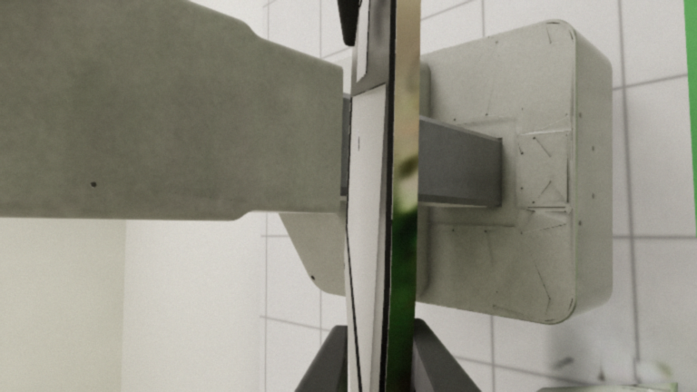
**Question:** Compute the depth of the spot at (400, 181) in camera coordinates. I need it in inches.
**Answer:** Roughly 3.7 inches from the viewpoint.

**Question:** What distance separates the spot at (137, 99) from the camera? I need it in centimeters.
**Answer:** Around 35.3 centimeters.

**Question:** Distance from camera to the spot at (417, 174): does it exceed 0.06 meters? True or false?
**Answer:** true

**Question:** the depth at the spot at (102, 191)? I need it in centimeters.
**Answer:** Its depth is about 33.4 centimeters.

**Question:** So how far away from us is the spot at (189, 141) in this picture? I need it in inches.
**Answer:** Estimated at 15.0 inches.

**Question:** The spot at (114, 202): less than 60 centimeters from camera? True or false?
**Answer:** true

